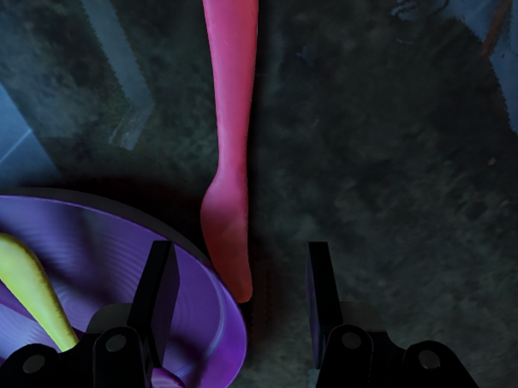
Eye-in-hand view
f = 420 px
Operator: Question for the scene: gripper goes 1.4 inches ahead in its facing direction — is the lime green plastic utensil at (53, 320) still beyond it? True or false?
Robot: False.
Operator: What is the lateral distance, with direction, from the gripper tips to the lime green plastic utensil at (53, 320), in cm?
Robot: 9.4 centimetres to the left.
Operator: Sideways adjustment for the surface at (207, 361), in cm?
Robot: 2.8 centimetres to the left.
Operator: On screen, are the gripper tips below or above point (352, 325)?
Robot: Above.
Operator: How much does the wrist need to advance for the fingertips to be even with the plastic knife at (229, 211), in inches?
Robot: 1.4 inches.
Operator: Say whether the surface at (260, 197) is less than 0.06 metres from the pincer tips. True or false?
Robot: True.
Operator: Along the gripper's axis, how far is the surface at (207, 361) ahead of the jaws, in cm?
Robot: 3.6 centimetres.
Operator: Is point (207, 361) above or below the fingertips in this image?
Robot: Below.
